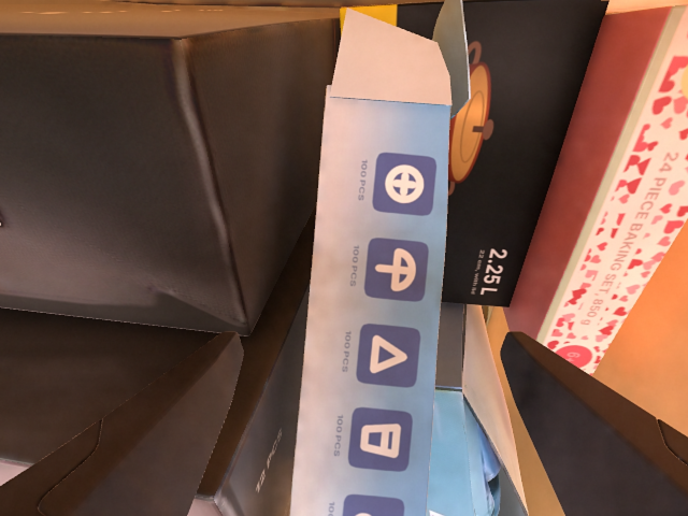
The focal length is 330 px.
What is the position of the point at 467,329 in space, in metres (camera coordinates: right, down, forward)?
(0.128, 0.074, 0.340)

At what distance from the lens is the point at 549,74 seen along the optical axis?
236 mm

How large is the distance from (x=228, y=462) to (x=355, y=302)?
0.247ft

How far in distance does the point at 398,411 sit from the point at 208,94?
14.4 cm

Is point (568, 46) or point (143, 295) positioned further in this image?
point (568, 46)

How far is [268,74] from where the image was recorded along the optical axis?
0.145 metres

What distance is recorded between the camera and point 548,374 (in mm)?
73

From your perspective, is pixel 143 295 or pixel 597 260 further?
pixel 597 260

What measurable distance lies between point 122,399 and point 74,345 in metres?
0.045

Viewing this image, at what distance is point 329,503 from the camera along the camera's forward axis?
15.1 cm

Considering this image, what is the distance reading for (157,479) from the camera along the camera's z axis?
6.4cm

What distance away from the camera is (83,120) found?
0.108 meters

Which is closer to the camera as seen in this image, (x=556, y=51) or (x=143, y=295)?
(x=143, y=295)

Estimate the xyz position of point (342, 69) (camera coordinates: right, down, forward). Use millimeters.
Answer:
(0, -85, 152)

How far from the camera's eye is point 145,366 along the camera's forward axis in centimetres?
14.7

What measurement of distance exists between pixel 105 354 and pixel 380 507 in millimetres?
140

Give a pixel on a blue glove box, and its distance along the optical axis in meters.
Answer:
(396,281), 0.150 meters

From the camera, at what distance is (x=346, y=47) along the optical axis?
152 millimetres
